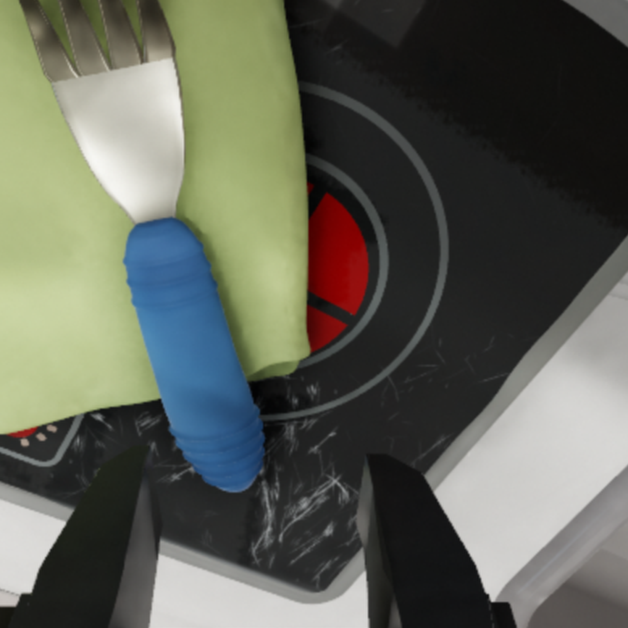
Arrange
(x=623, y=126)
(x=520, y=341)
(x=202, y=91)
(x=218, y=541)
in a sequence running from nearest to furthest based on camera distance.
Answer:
(x=202, y=91)
(x=623, y=126)
(x=520, y=341)
(x=218, y=541)

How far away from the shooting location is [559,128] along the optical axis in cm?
16.5

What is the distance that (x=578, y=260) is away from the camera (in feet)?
0.595

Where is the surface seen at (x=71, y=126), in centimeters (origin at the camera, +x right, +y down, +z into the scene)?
(-4.9, -3.8, 14.4)

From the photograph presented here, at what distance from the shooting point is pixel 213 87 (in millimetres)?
145

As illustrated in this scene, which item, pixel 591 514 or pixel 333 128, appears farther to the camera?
pixel 591 514

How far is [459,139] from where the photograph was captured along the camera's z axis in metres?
0.164

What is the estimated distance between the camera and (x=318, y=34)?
0.496 ft

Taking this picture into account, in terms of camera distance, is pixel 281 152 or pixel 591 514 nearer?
pixel 281 152

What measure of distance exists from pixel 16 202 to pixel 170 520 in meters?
0.108

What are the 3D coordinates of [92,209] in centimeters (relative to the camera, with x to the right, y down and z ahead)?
(-4.8, -2.3, 15.5)

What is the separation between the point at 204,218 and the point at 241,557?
11.8cm

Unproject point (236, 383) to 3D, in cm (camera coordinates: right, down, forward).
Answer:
(-1.9, 1.7, 17.0)

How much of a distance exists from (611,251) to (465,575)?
10.4 centimetres

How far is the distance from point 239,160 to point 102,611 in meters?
0.093

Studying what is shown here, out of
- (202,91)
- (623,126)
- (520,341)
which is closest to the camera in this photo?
(202,91)

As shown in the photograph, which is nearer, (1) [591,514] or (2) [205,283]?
(2) [205,283]

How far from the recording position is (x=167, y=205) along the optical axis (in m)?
0.152

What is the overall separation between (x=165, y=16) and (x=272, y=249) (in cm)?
5.2

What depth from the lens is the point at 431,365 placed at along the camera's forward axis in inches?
7.60

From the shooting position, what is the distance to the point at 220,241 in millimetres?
161

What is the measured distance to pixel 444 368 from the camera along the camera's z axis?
0.636 feet

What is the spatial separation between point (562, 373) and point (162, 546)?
131 mm
